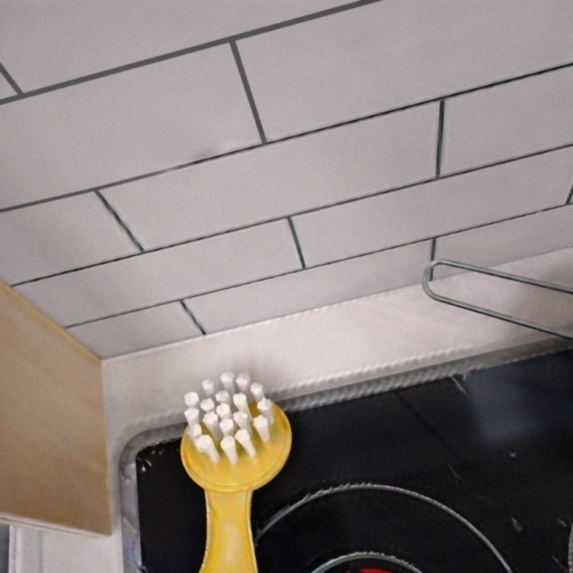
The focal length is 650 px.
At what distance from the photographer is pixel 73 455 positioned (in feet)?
0.762

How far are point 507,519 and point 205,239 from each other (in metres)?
0.141

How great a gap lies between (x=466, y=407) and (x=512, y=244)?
68 mm

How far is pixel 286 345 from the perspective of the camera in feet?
0.885

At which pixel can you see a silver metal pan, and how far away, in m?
(471, 268), 0.232 m

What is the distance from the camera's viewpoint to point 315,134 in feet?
0.581

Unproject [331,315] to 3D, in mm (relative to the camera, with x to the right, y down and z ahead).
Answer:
(19, 12, 272)

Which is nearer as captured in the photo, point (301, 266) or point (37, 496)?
point (37, 496)

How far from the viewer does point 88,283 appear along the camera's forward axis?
0.224m

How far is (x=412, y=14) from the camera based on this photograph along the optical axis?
147 mm

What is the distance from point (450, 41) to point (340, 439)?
148mm

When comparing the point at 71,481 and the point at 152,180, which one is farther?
the point at 71,481

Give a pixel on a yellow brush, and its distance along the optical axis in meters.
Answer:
[221, 433], 0.237 meters

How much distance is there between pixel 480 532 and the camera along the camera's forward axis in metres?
0.223

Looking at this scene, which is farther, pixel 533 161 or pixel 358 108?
pixel 533 161

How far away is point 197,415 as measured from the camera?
0.232 metres

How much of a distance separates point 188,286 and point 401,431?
0.096 meters

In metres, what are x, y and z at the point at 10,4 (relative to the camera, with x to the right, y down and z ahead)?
(-0.054, -0.056, 0.127)

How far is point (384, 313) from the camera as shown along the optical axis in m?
0.269
